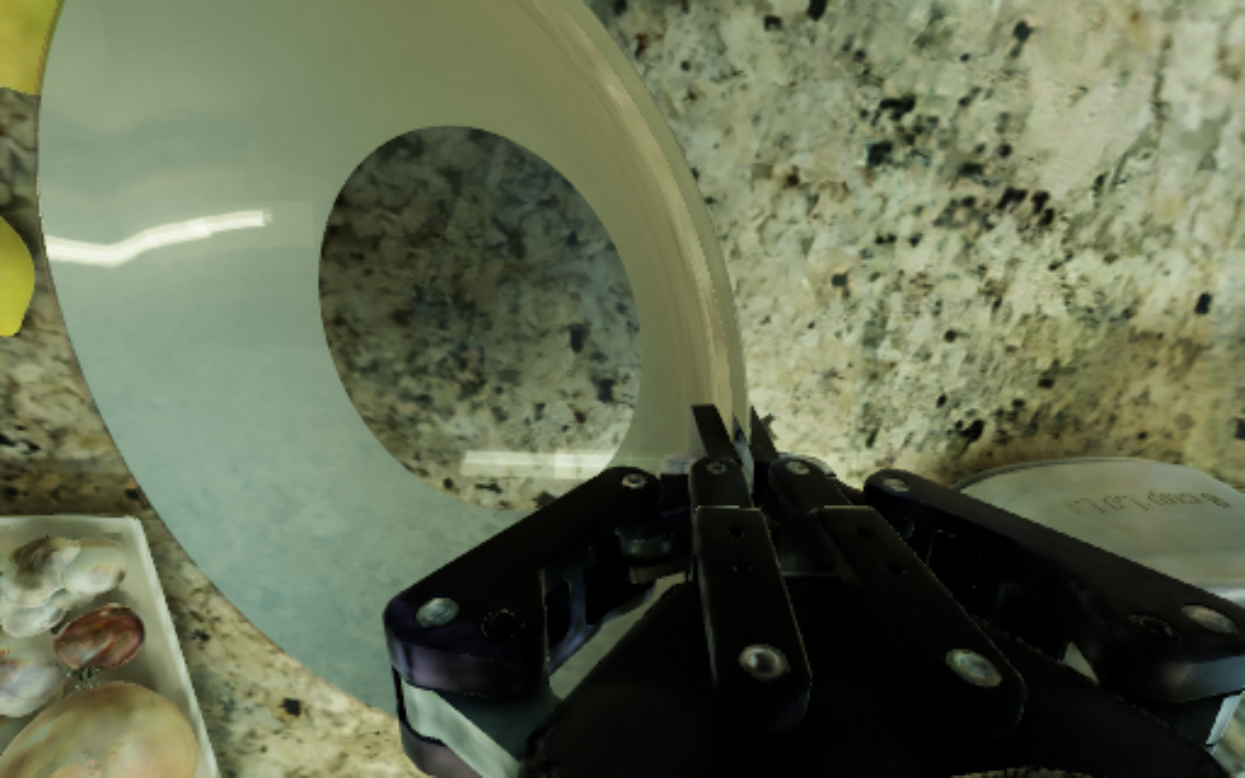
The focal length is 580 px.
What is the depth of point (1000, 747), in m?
0.067
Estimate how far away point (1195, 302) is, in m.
0.323
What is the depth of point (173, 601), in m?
0.358
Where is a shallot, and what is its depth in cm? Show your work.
Position in the image: (110, 643)
Endpoints: (88, 612), (115, 665)
Size in the image = sqrt((115 - 88)^2 + (665 - 612)^2) = 59 px
Physical size: about 3.3 cm
Distance from the camera = focal length * physical size / size in the image = 580 * 3.3 / 59 = 32.4 cm
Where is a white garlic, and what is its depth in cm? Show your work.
Position in the image: (27, 572)
Endpoints: (38, 537), (73, 607)
Size in the image = sqrt((73 - 38)^2 + (607 - 537)^2) = 78 px
Physical size: about 3.9 cm
Distance from the camera = focal length * physical size / size in the image = 580 * 3.9 / 78 = 29.0 cm
